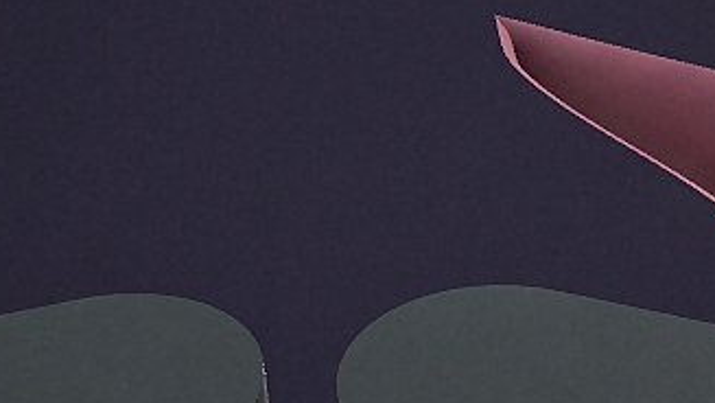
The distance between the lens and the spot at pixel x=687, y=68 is 27.4 centimetres.
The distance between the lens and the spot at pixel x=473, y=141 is 25.5 centimetres.
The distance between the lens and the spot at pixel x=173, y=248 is 23.5 centimetres.
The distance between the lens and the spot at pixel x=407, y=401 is 8.6 centimetres.
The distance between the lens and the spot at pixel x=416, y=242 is 23.1 centimetres.
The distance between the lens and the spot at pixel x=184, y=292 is 22.5 centimetres.
